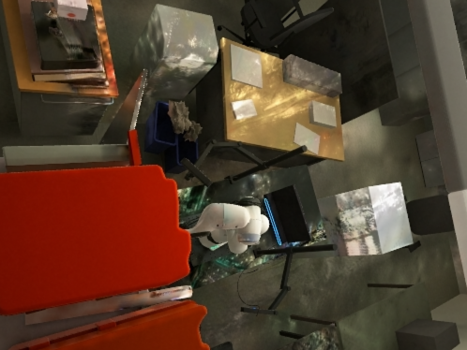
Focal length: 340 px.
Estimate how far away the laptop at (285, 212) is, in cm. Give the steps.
Real span ≈ 37.6 cm
Opposite edges: (278, 190), (296, 242)
Span in pixels = √((296 − 278)² + (242 − 190)²) = 55 px
Distance from the camera = focal length × real span / span in pixels = 340 × 37.6 / 55 = 232.4 cm
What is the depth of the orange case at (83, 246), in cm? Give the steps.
Real span ≈ 33.8 cm
Opposite edges: (67, 169), (96, 301)
Span in pixels = √((96 − 67)² + (301 − 169)²) = 135 px
Distance from the camera = focal length × real span / span in pixels = 340 × 33.8 / 135 = 85.1 cm
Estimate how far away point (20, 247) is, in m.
0.769
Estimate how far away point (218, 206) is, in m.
1.397
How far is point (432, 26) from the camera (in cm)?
78.0
